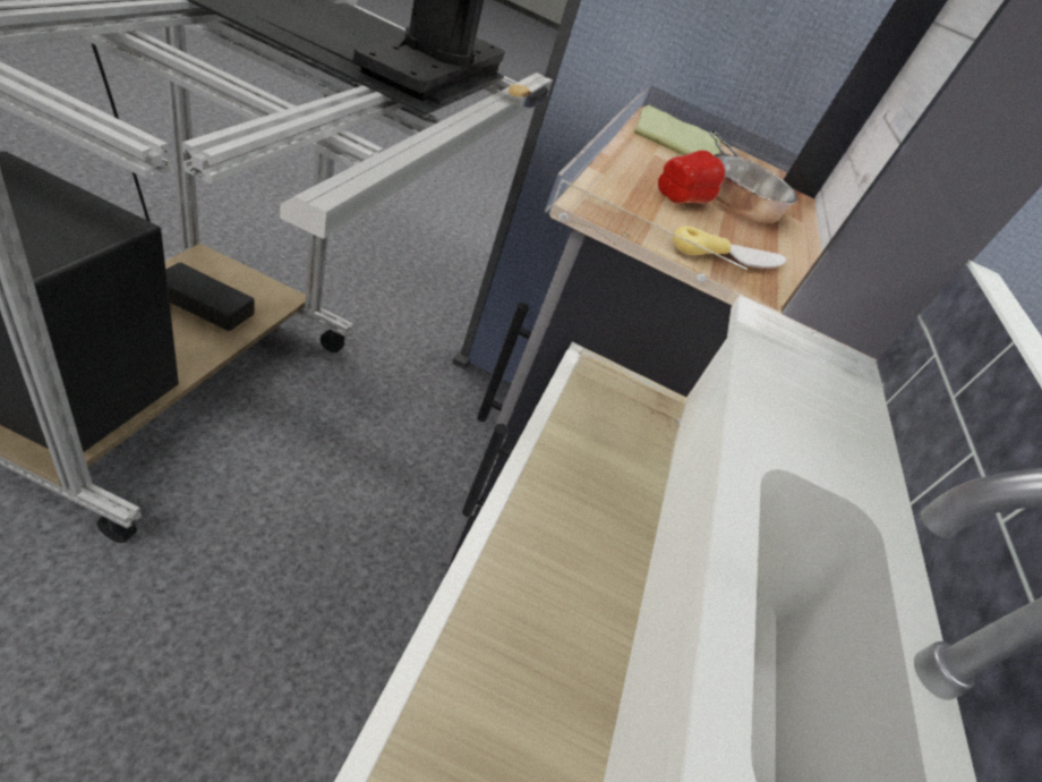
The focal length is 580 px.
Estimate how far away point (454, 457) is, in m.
0.999
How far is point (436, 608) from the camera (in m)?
0.320
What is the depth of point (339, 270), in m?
1.254
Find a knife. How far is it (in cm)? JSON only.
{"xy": [705, 240], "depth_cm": 47.4}
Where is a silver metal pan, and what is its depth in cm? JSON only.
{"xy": [766, 201], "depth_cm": 57.5}
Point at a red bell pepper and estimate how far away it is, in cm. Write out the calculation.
Location: (692, 179)
Opposite edges: (658, 178), (724, 175)
Span in pixels = √((724 - 658)² + (178 - 175)²) = 66 px
Actual span ≈ 6.2 cm
Distance = focal length · actual span / span in pixels = 580 · 6.2 / 66 = 54.5 cm
